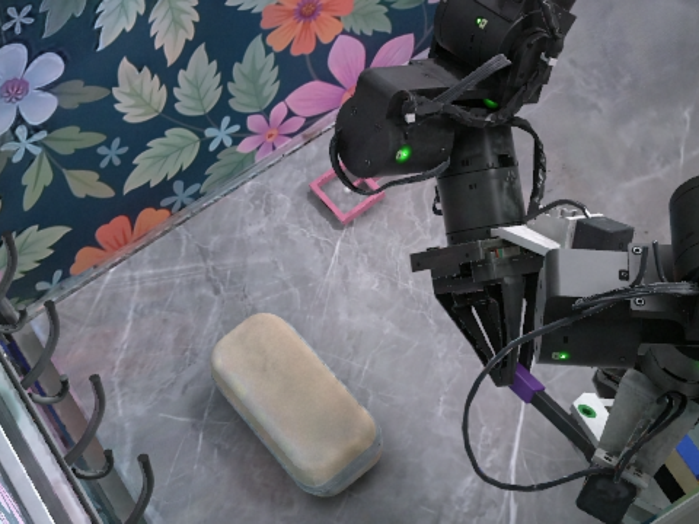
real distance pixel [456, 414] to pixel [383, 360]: 0.09 m
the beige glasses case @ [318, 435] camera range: 1.95 m
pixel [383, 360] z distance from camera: 2.04 m
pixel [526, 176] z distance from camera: 2.11 m
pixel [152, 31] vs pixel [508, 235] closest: pixel [508, 235]
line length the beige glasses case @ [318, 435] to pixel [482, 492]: 0.13 m
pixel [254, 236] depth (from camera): 2.17 m
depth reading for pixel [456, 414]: 1.98 m
